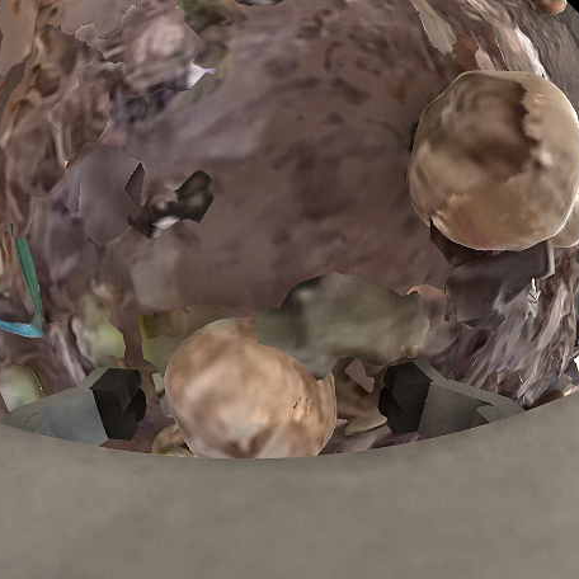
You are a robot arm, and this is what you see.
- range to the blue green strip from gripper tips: 95 millimeters.
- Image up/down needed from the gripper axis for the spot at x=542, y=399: Down.
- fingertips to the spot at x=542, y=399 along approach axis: 20 millimeters.
